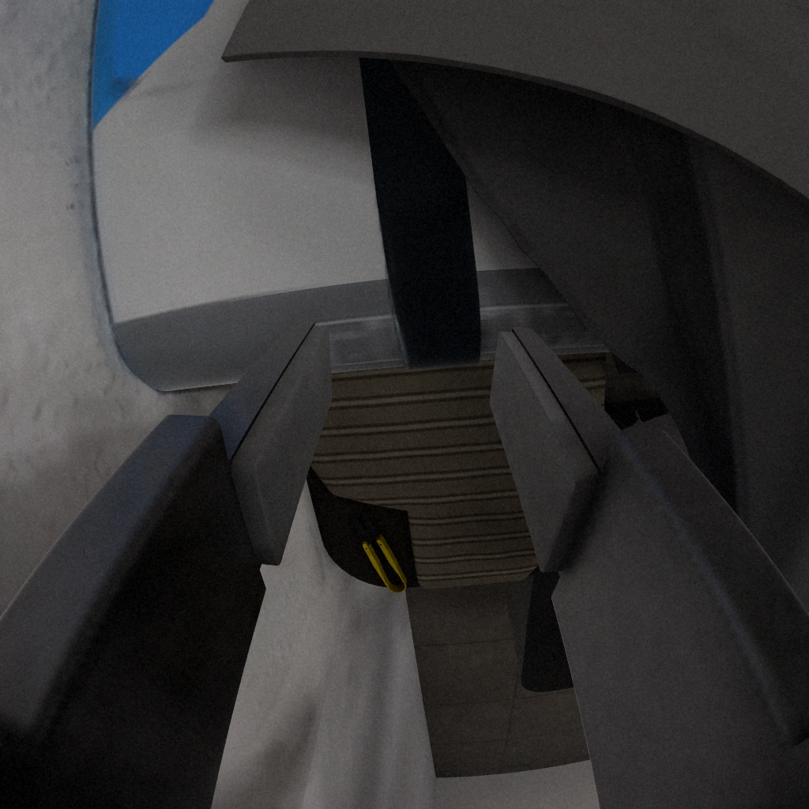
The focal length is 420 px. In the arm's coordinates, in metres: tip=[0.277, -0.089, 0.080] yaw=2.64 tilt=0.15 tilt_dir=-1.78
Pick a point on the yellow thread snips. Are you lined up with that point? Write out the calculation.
Yellow thread snips: at (390, 556)
Going straight down, the gripper lands at: (417, 322)
Offset right in the picture ≈ -0.020 m
Offset up in the picture ≈ -0.253 m
Picture right, in the arm's axes = (cos(yaw), sin(yaw)) = (cos(2.64), sin(2.64)) = (-0.877, 0.481)
Picture up, in the arm's axes = (-sin(yaw), cos(yaw)) = (-0.481, -0.877)
Move = offset right * picture right + offset up * picture up = -0.020 * (-0.877, 0.481) + (-0.253) * (-0.481, -0.877) = (0.139, 0.212) m
Target = tip + move = (0.277, -0.089) + (0.139, 0.212) = (0.416, 0.123) m
Length of the move = sqrt(0.139^2 + 0.212^2) = 0.254 m
Lined up (within 0.02 m)? 0.254 >= 0.02, so no
